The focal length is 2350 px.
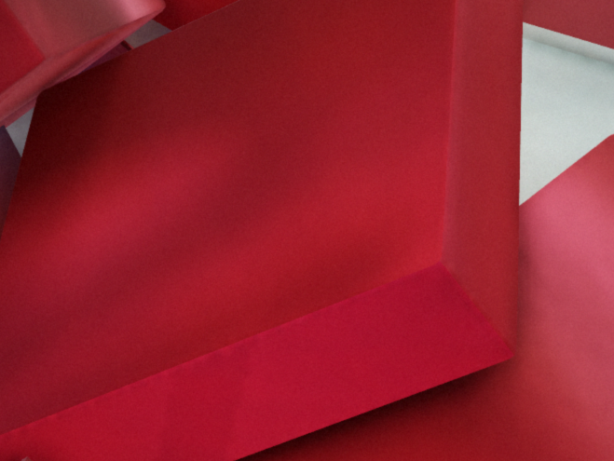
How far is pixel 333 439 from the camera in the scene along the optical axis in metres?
0.36

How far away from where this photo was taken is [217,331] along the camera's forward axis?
34.6 centimetres

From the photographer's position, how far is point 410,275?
0.33 metres

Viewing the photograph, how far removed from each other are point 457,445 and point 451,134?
4.8 cm

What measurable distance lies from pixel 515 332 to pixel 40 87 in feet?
0.38

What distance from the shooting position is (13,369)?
37.0 cm

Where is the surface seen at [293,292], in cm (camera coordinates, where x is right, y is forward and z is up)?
(-0.2, 34.2, -0.9)

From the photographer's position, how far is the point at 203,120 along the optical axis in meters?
0.39

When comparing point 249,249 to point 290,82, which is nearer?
point 249,249

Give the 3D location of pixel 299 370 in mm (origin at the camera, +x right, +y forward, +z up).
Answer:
(-1, 345, -21)

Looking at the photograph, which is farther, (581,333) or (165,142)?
(165,142)

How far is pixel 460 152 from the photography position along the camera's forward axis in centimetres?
34.9

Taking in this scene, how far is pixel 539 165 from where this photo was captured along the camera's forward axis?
1.430 ft

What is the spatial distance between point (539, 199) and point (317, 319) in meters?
0.05

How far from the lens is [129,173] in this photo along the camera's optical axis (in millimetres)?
391

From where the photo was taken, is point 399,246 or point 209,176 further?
point 209,176
